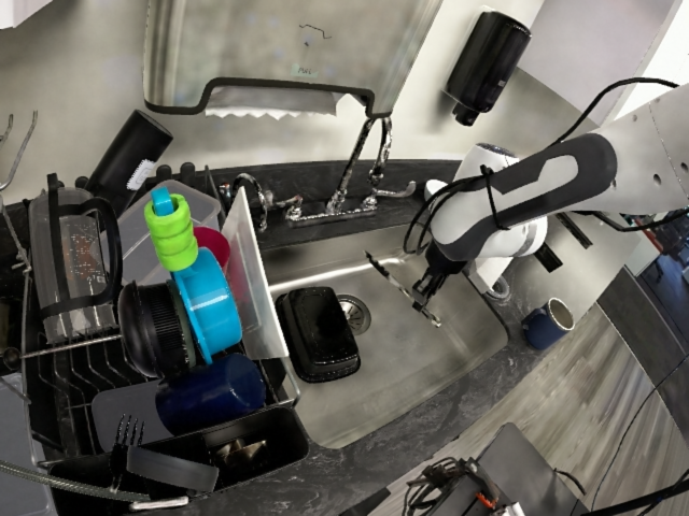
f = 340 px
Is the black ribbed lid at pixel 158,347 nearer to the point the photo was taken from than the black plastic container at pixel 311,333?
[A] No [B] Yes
[B]
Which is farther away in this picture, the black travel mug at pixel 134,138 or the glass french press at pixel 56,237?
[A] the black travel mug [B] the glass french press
[A]
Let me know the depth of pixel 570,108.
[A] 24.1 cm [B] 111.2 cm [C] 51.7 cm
[B]
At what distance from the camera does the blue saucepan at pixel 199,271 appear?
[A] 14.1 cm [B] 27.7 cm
[B]
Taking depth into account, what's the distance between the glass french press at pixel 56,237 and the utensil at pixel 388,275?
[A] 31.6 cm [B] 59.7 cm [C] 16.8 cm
[B]
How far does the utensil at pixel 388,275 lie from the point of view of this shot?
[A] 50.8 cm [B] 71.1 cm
[B]
